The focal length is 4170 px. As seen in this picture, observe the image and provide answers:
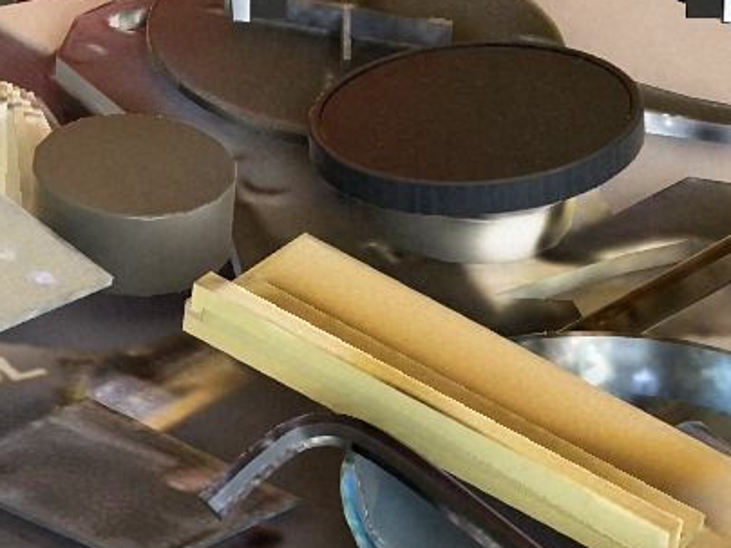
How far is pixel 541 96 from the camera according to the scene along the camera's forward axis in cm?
92.0

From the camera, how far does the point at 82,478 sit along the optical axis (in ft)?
2.69

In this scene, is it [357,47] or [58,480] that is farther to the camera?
[357,47]

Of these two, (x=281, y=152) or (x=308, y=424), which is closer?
(x=308, y=424)

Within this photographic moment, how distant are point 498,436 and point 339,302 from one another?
0.06 meters

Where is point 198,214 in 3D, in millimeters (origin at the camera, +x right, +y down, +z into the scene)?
(-35, -12, 871)

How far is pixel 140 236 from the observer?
34.14 inches

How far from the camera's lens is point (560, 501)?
787mm

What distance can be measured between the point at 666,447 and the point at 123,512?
0.349 ft

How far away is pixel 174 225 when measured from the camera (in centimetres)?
86.8

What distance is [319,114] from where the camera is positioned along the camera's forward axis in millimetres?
919

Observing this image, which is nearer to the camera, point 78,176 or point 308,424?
point 308,424

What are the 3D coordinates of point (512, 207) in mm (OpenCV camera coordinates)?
(31, -14, 886)

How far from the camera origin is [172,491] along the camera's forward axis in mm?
821

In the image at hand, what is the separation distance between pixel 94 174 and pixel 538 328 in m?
0.10

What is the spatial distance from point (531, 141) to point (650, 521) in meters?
0.15

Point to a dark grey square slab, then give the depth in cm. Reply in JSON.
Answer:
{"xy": [51, 483], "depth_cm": 81.8}

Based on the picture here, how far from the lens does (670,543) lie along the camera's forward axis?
77.6 centimetres

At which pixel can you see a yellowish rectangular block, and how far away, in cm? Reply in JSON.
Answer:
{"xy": [465, 369], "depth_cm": 82.3}
